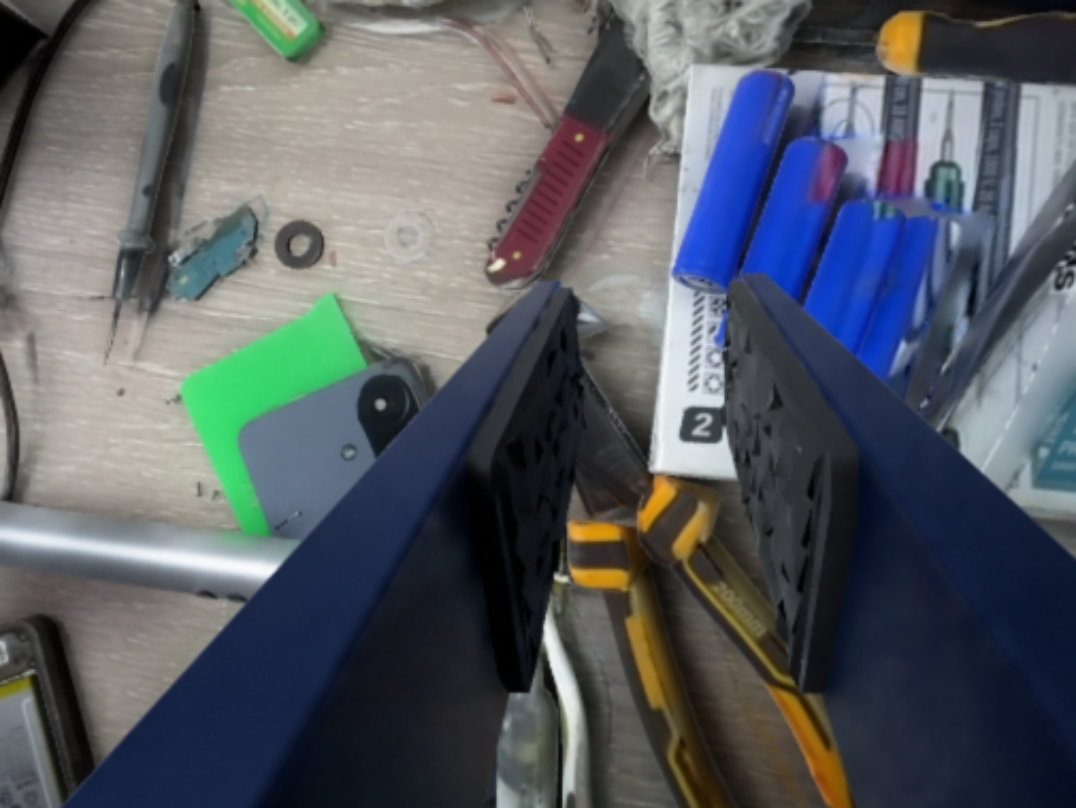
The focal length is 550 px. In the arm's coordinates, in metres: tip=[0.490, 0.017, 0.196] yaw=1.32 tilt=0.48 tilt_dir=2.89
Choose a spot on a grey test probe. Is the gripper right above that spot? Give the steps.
Grey test probe: pixel (175, 79)
Spot straight below the gripper: (650, 386)
Offset right in the picture ≈ -0.180 m
Offset up in the picture ≈ 0.122 m
Picture right, in the arm's axes = (cos(yaw), sin(yaw)) = (cos(1.32), sin(1.32)) = (0.248, 0.969)
Picture up, in the arm's axes = (-sin(yaw), cos(yaw)) = (-0.969, 0.248)
Move = offset right * picture right + offset up * picture up = -0.180 * (0.248, 0.969) + 0.122 * (-0.969, 0.248) = (-0.163, -0.144) m
New position = tip + move = (0.490, 0.017) + (-0.163, -0.144) = (0.327, -0.127) m
Distance to move = sqrt((-0.163)^2 + (-0.144)^2) = 0.217 m
Lined up (within 0.02 m)? 0.217 >= 0.02, so no
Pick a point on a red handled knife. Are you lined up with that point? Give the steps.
Red handled knife: pixel (610, 103)
Spot straight below the gripper: (650, 386)
Offset right in the picture ≈ -0.012 m
Offset up in the picture ≈ 0.100 m
Picture right, in the arm's axes = (cos(yaw), sin(yaw)) = (cos(1.32), sin(1.32)) = (0.248, 0.969)
Picture up, in the arm's axes = (-sin(yaw), cos(yaw)) = (-0.969, 0.248)
Move = offset right * picture right + offset up * picture up = -0.012 * (0.248, 0.969) + 0.100 * (-0.969, 0.248) = (-0.100, 0.013) m
New position = tip + move = (0.490, 0.017) + (-0.100, 0.013) = (0.390, 0.030) m
Distance to move = sqrt((-0.100)^2 + 0.013^2) = 0.101 m
Lined up (within 0.02 m)? 0.101 >= 0.02, so no
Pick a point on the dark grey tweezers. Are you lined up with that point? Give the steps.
Dark grey tweezers: pixel (1053, 224)
Spot straight below the gripper: (650, 386)
Offset right in the picture ≈ 0.124 m
Offset up in the picture ≈ 0.045 m
Picture right, in the arm's axes = (cos(yaw), sin(yaw)) = (cos(1.32), sin(1.32)) = (0.248, 0.969)
Picture up, in the arm's axes = (-sin(yaw), cos(yaw)) = (-0.969, 0.248)
Move = offset right * picture right + offset up * picture up = 0.124 * (0.248, 0.969) + 0.045 * (-0.969, 0.248) = (-0.013, 0.131) m
New position = tip + move = (0.490, 0.017) + (-0.013, 0.131) = (0.477, 0.148) m
Distance to move = sqrt((-0.013)^2 + 0.131^2) = 0.132 m
Lined up (within 0.02 m)? 0.132 >= 0.02, so no
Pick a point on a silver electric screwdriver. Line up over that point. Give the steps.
Silver electric screwdriver: pixel (135, 553)
Spot straight below the gripper: (650, 386)
Offset right in the picture ≈ -0.173 m
Offset up in the picture ≈ -0.053 m
Picture right, in the arm's axes = (cos(yaw), sin(yaw)) = (cos(1.32), sin(1.32)) = (0.248, 0.969)
Picture up, in the arm's axes = (-sin(yaw), cos(yaw)) = (-0.969, 0.248)
Move = offset right * picture right + offset up * picture up = -0.173 * (0.248, 0.969) + (-0.053) * (-0.969, 0.248) = (0.008, -0.181) m
New position = tip + move = (0.490, 0.017) + (0.008, -0.181) = (0.498, -0.164) m
Distance to move = sqrt(0.008^2 + (-0.181)^2) = 0.181 m
Lined up before moving (within 0.02 m)? 0.181 >= 0.02, so no
